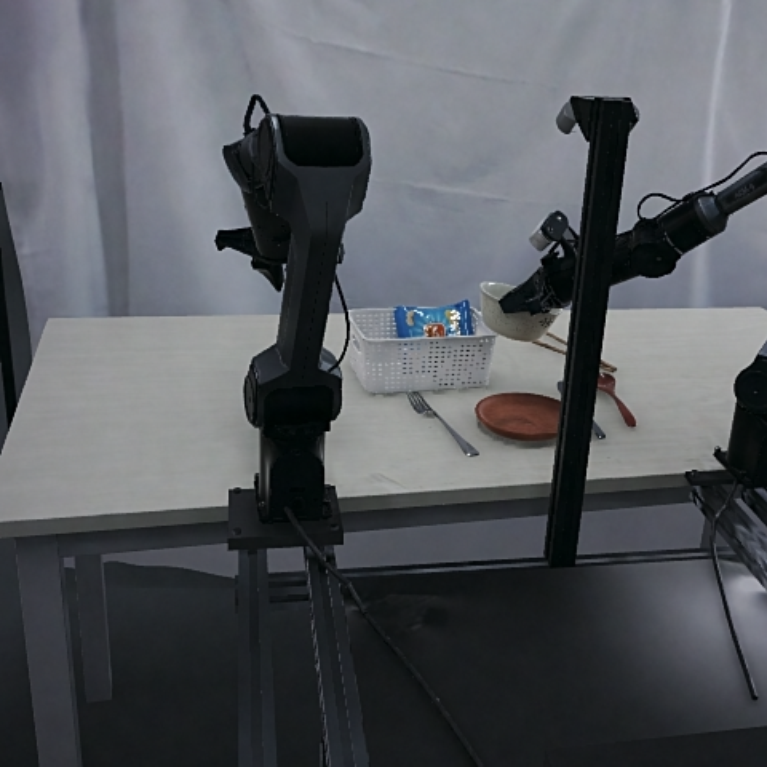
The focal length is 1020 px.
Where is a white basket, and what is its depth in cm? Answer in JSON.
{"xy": [389, 365], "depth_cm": 152.5}
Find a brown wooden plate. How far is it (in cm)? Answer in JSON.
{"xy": [542, 424], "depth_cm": 146.1}
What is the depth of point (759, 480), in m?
1.286
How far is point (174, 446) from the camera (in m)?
1.325
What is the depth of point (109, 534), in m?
1.195
